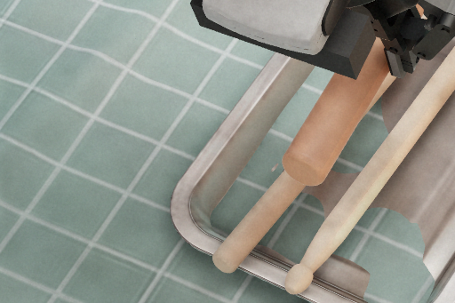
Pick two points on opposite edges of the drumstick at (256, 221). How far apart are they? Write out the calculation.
True span ≈ 1.5 cm
Edge pixels: (247, 214), (267, 231)
Span in the image = √((267 - 247)² + (231 - 214)²) = 26 px
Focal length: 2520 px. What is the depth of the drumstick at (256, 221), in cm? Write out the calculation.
Distance = focal length × true span / span in the image = 2520 × 1.5 / 26 = 145.4 cm
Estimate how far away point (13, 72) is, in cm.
155.9
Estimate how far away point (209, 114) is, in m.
1.533
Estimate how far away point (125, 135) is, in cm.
152.7
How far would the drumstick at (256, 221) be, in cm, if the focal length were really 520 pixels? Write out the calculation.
Distance = focal length × true span / span in the image = 520 × 1.5 / 26 = 30.0 cm
